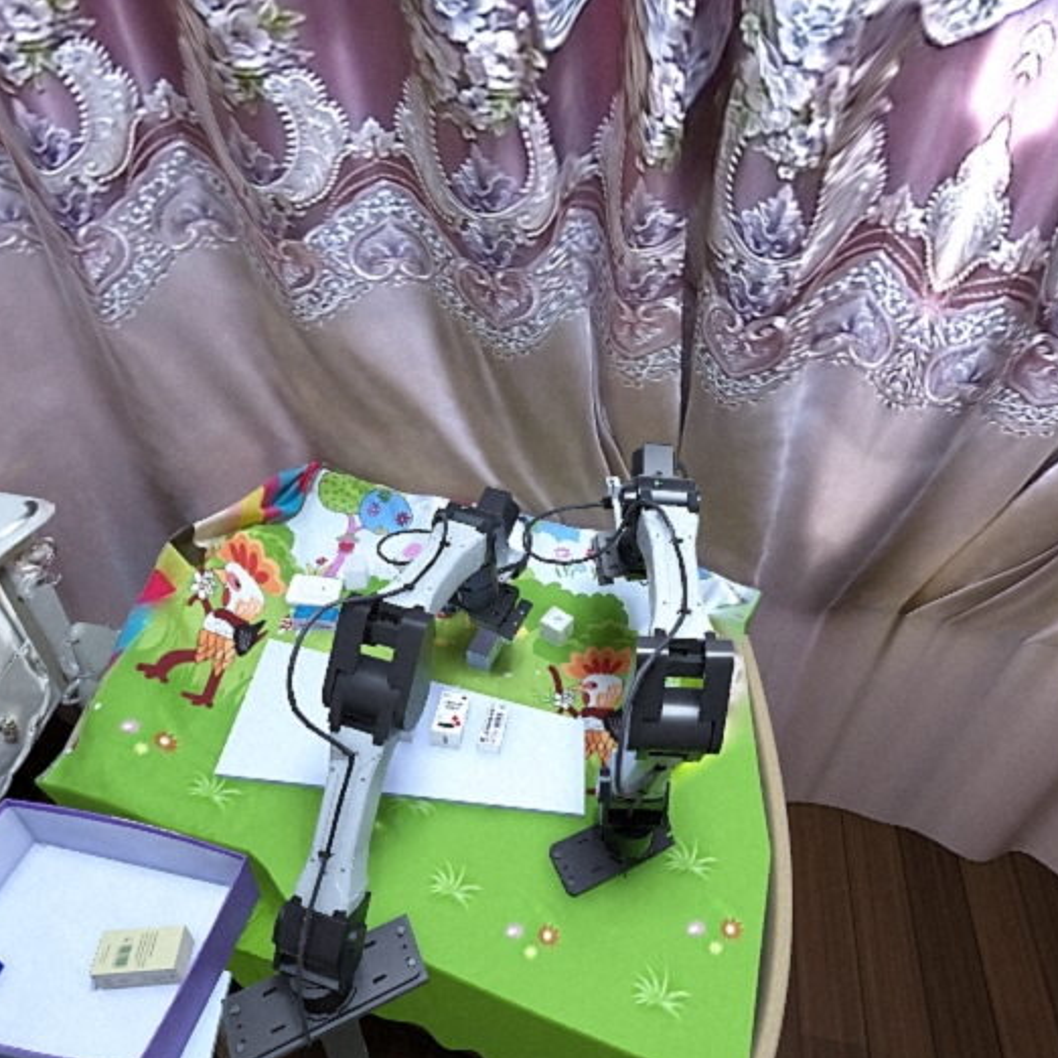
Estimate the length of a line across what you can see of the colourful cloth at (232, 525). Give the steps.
True size ≈ 15.8 cm
Opposite edges: (196, 547), (275, 501)
Size in pixels = √((275 − 196)² + (547 − 501)²) = 91 px
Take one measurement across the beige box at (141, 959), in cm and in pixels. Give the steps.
True size ≈ 6.8 cm
Opposite edges: (139, 928), (144, 986)
Size in pixels = √((144 − 139)² + (986 − 928)²) = 58 px
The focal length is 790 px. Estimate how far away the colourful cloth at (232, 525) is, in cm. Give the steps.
Depth = focal length × true size ÷ size in pixels = 790 × 15.8 ÷ 91 = 137.2 cm
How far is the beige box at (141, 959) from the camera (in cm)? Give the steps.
Depth = focal length × true size ÷ size in pixels = 790 × 6.8 ÷ 58 = 92.6 cm
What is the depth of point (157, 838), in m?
1.03
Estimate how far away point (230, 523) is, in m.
1.29
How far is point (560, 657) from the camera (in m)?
1.28
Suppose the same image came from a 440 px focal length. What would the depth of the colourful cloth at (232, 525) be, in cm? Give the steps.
Depth = focal length × true size ÷ size in pixels = 440 × 15.8 ÷ 91 = 76.4 cm
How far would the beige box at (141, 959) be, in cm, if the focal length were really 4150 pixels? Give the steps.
Depth = focal length × true size ÷ size in pixels = 4150 × 6.8 ÷ 58 = 486.6 cm
